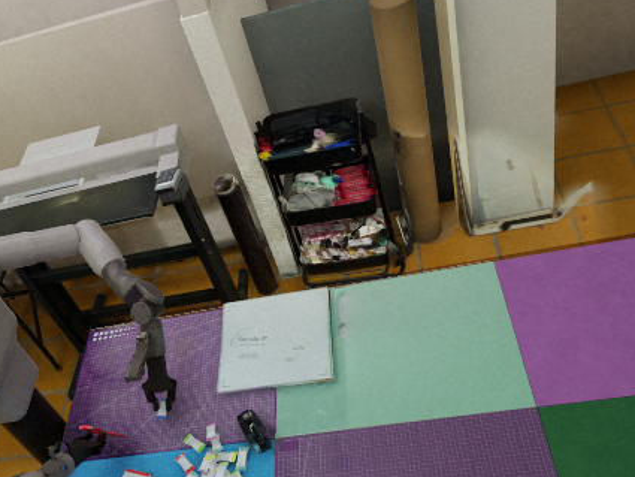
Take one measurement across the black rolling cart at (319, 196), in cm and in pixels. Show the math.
Physical size ≈ 40.9 cm
Opposite edges: (279, 205), (380, 183)
Apparent size = √((380 - 279)² + (205 - 183)²) = 103 px
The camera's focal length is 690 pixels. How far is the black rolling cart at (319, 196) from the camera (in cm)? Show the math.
Depth = focal length · physical size / apparent size = 690 · 40.9 / 103 = 274.0 cm
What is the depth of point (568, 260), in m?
1.750
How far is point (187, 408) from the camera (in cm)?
180.3
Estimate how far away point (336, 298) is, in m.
1.905
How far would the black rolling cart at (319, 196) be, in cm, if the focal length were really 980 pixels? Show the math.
Depth = focal length · physical size / apparent size = 980 · 40.9 / 103 = 389.1 cm
